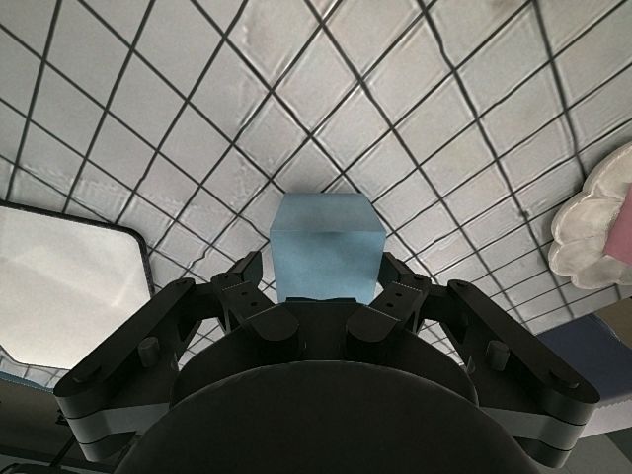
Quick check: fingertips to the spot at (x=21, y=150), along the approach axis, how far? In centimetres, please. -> 2.8 cm
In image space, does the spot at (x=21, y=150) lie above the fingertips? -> yes
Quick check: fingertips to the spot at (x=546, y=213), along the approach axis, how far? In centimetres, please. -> 4.1 cm
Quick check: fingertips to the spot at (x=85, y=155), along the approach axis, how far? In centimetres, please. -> 2.9 cm
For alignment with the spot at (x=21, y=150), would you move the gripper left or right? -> left
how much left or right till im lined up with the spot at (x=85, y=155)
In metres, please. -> left: 0.188 m
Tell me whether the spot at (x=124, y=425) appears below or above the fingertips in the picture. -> below
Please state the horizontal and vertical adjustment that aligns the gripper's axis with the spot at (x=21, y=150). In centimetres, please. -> left: 23.8 cm / up: 8.1 cm
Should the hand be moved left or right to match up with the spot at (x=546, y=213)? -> right
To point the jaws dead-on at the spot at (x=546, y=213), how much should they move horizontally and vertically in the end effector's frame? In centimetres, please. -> right: 20.7 cm / up: 2.9 cm
